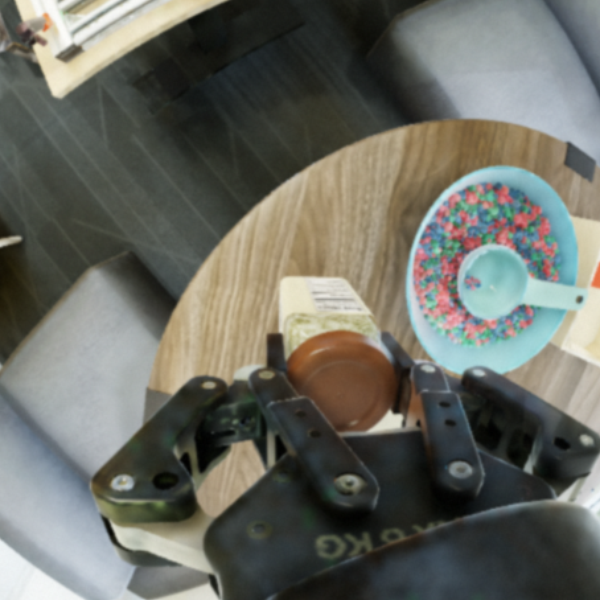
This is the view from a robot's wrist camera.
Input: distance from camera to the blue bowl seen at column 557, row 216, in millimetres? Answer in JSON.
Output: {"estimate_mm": 268}
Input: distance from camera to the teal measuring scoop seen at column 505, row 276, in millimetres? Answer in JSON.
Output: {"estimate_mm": 291}
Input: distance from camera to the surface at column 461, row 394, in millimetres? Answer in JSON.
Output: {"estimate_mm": 119}
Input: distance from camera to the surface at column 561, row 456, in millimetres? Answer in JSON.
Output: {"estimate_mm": 76}
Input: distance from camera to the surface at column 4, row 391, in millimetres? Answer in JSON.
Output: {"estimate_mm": 1008}
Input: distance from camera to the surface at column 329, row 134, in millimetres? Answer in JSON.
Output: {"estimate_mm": 1252}
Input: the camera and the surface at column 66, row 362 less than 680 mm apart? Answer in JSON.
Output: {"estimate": false}
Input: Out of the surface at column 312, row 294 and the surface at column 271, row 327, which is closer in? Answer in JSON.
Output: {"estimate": "surface at column 312, row 294"}
